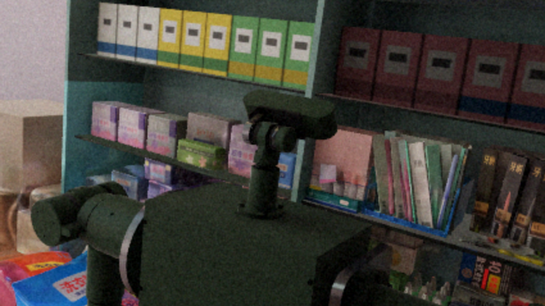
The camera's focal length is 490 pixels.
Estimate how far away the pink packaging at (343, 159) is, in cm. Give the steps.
Physical span ≈ 19.0 cm
Edges: (334, 194), (352, 126)
Span in pixels = √((352 − 334)² + (194 − 126)²) = 70 px
Distance = focal length × physical span ÷ span in pixels = 490 × 19.0 ÷ 70 = 133.0 cm
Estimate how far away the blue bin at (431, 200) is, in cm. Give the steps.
Physical span ≈ 27.2 cm
Edges: (369, 178), (470, 195)
Span in pixels = √((470 − 369)² + (195 − 178)²) = 102 px
Distance = focal length × physical span ÷ span in pixels = 490 × 27.2 ÷ 102 = 130.7 cm
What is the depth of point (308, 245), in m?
0.637
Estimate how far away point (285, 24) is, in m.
1.392
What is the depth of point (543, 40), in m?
1.308
